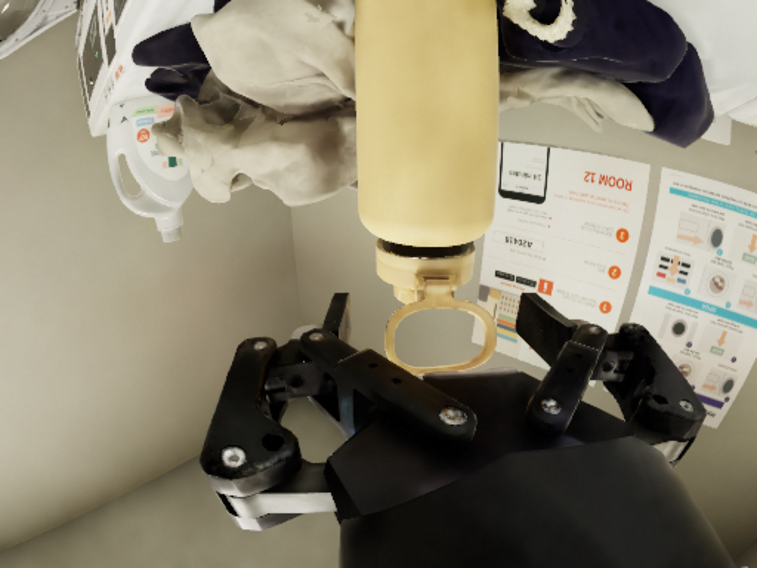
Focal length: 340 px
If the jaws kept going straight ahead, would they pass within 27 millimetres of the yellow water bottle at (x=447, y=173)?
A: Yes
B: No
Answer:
B
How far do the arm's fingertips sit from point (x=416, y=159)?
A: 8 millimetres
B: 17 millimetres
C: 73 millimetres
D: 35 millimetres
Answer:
C
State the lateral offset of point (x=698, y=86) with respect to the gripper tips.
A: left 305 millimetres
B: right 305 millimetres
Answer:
B
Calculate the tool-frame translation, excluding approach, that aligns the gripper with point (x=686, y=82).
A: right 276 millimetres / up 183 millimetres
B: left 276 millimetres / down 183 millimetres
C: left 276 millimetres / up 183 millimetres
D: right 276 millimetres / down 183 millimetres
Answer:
A
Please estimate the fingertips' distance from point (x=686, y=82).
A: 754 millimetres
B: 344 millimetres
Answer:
B
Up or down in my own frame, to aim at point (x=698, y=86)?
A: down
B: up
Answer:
B
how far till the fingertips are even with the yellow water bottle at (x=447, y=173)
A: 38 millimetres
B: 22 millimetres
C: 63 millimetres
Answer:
B
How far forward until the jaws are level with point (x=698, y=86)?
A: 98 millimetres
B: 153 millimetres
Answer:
A
